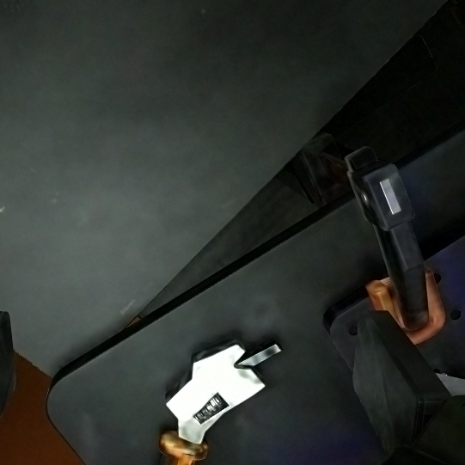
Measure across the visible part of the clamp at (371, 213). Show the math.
Physical size ≈ 12.6 cm
Edges: (324, 132), (439, 330)
Size in pixels = √((439 - 324)² + (330 - 132)²) = 229 px
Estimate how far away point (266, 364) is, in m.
0.314
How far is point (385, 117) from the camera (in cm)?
105.4
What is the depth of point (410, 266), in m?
0.259
